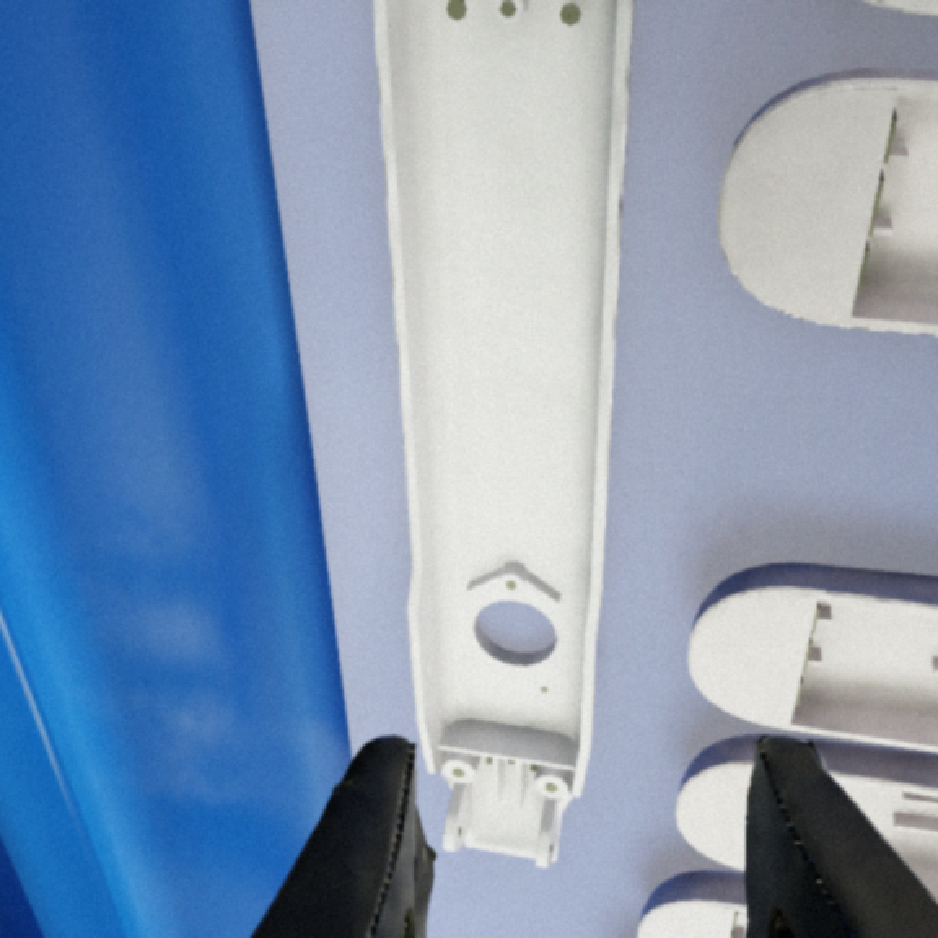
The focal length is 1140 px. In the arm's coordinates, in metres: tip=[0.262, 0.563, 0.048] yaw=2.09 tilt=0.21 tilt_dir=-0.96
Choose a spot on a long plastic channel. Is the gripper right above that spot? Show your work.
Long plastic channel: at (513, 756)
Spot straight below the gripper: (654, 412)
Gap right in the image ≈ -0.017 m
Gap up in the image ≈ -0.062 m
Image right, in the arm's axes = (cos(yaw), sin(yaw)) = (cos(2.09), sin(2.09)) = (-0.496, 0.868)
Image up, in the arm's axes = (-sin(yaw), cos(yaw)) = (-0.868, -0.496)
Move = gap right × image right + gap up × image up = -0.017 × (-0.496, 0.868) + (-0.062) × (-0.868, -0.496) = (0.062, 0.016) m
Target = tip + move = (0.262, 0.563) + (0.062, 0.016) = (0.324, 0.579) m
Length of the move = √(0.062² + 0.016²) = 0.064 m
Lined up (within 0.02 m)? 0.064 ≥ 0.02, so no
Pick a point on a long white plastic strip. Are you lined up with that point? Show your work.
Long white plastic strip: at (842, 188)
Spot straight below the gripper: (654, 412)
Gap right in the image ≈ 0.018 m
Gap up in the image ≈ 0.039 m
Image right, in the arm's axes = (cos(yaw), sin(yaw)) = (cos(2.09), sin(2.09)) = (-0.496, 0.868)
Image up, in the arm's axes = (-sin(yaw), cos(yaw)) = (-0.868, -0.496)
Move = gap right × image right + gap up × image up = 0.018 × (-0.496, 0.868) + 0.039 × (-0.868, -0.496) = (-0.043, -0.004) m
Target = tip + move = (0.262, 0.563) + (-0.043, -0.004) = (0.219, 0.559) m
Length of the move = √((-0.043)² + (-0.004)²) = 0.043 m
Lined up (within 0.02 m)? 0.043 ≥ 0.02, so no
